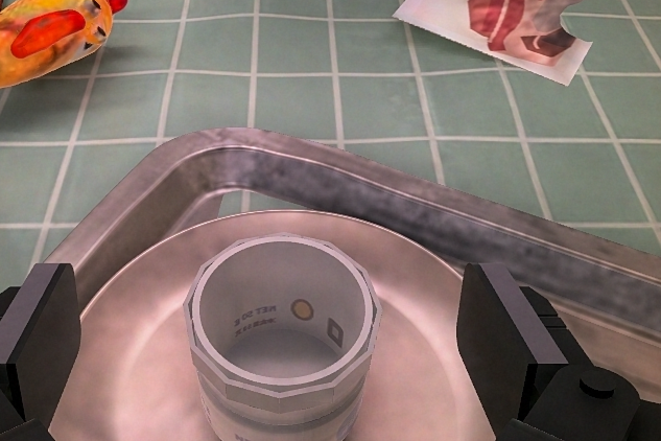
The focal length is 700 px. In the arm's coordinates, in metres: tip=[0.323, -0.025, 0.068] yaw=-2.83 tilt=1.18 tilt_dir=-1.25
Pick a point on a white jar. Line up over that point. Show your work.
White jar: pixel (258, 348)
Spot straight below the gripper: (270, 418)
Offset right in the picture ≈ -0.003 m
Offset up in the picture ≈ 0.023 m
Picture right, in the arm's axes = (cos(yaw), sin(yaw)) = (cos(-2.83), sin(-2.83)) = (-0.952, -0.307)
Picture up, in the arm's axes = (-sin(yaw), cos(yaw)) = (0.307, -0.952)
Move = offset right × picture right + offset up × picture up = -0.003 × (-0.952, -0.307) + 0.023 × (0.307, -0.952) = (0.010, -0.021) m
Goal = tip + move = (0.323, -0.025) + (0.010, -0.021) = (0.333, -0.046) m
Distance to move = √(0.010² + (-0.021)²) = 0.023 m
Lined up to begin with (within 0.02 m)? 0.023 ≥ 0.02, so no
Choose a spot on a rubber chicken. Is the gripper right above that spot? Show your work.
Rubber chicken: pixel (54, 37)
Spot straight below the gripper: (270, 418)
Offset right in the picture ≈ -0.086 m
Offset up in the picture ≈ 0.154 m
Picture right, in the arm's axes = (cos(yaw), sin(yaw)) = (cos(-2.83), sin(-2.83)) = (-0.952, -0.307)
Picture up, in the arm's axes = (-sin(yaw), cos(yaw)) = (0.307, -0.952)
Move = offset right × picture right + offset up × picture up = -0.086 × (-0.952, -0.307) + 0.154 × (0.307, -0.952) = (0.129, -0.120) m
Goal = tip + move = (0.323, -0.025) + (0.129, -0.120) = (0.452, -0.145) m
Distance to move = √(0.129² + (-0.120)²) = 0.176 m
Lined up (within 0.02 m)? 0.176 ≥ 0.02, so no
